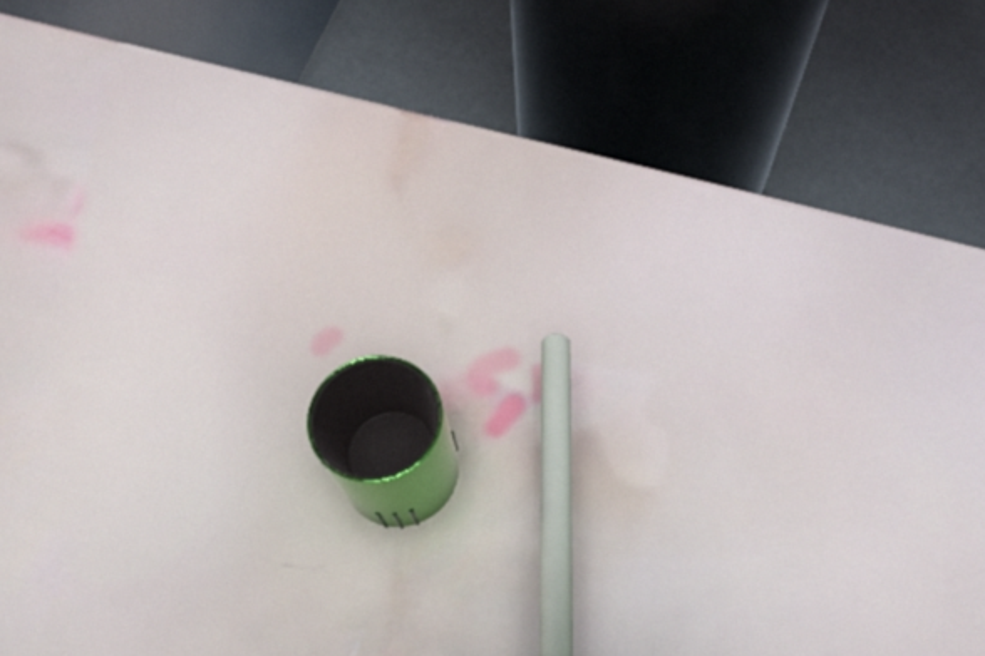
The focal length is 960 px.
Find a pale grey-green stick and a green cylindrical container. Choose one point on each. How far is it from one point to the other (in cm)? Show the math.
Pale grey-green stick: at (560, 353), depth ≈ 26.0 cm
Green cylindrical container: at (366, 419), depth ≈ 27.7 cm
Offset in the image plane ≈ 5.9 cm
Depth offset = 27.7 - 26.0 = 1.7 cm
Straight-line distance = √(offset in the image plane² + depth offset²) = √(5.9² + 1.7²) = 6.1 cm
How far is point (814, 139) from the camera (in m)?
0.586
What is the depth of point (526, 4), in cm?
36.8
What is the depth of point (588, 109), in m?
0.386
